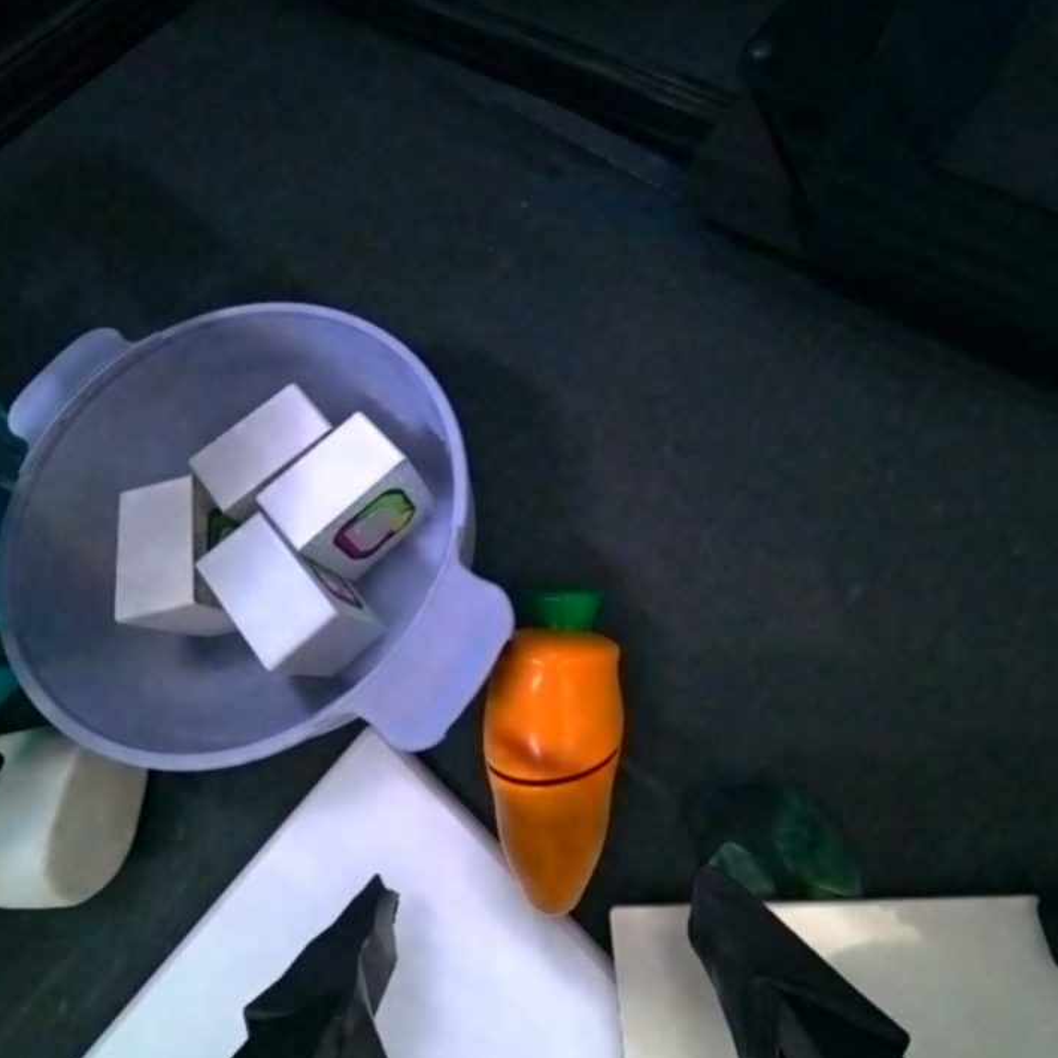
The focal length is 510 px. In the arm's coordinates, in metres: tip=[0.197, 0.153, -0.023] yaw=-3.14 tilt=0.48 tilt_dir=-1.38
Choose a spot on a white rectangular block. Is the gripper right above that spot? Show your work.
White rectangular block: pixel (329, 614)
Going straight down, the gripper lands at: (547, 865)
Gap right in the image: about -0.051 m
Gap up in the image: about 0.056 m
Image right, in the arm's axes = (cos(yaw), sin(yaw)) = (cos(-3.14), sin(-3.14)) = (-1.000, -0.002)
Image up, in the arm's axes = (-sin(yaw), cos(yaw)) = (0.002, -1.000)
Move = gap right * image right + gap up * image up = -0.051 * (-1.000, -0.002) + 0.056 * (0.002, -1.000) = (0.051, -0.056) m
Goal = tip + move = (0.197, 0.153) + (0.051, -0.056) = (0.248, 0.097) m
Distance to move = sqrt(0.051^2 + (-0.056)^2) = 0.076 m
Lined up (within 0.02 m)? 0.076 >= 0.02, so no
